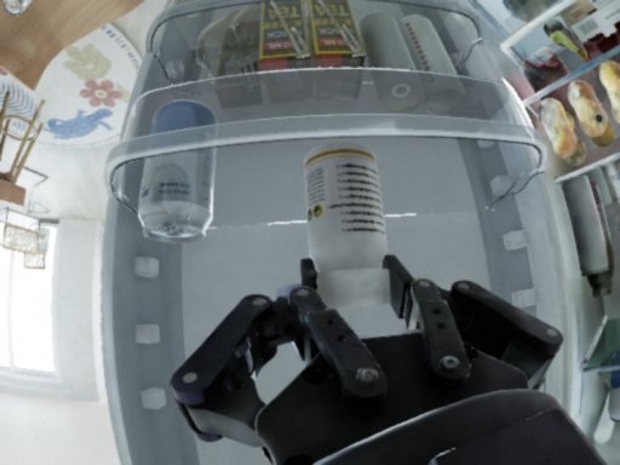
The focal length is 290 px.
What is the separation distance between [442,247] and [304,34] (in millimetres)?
276

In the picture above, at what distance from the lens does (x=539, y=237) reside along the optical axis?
0.230 meters

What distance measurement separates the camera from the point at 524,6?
1.448ft

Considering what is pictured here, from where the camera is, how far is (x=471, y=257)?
298 millimetres

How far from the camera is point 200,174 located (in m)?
0.223

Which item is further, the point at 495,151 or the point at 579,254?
the point at 579,254

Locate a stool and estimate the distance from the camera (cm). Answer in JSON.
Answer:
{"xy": [12, 190], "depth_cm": 106.8}

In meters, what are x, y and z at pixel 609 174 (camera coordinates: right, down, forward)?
(0.479, -0.092, 0.289)

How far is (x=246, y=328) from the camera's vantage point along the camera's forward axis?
9.9 centimetres

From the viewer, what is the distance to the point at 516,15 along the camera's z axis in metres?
0.478

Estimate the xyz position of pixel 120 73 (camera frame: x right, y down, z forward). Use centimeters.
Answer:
(-107.9, -90.7, 126.2)

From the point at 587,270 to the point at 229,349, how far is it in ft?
1.735

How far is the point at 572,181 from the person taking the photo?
1.146 ft

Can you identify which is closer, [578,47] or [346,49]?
[346,49]

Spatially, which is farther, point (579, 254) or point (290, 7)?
point (579, 254)

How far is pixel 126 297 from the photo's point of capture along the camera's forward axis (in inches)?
8.45

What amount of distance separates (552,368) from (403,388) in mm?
259

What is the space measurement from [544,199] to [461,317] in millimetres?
203
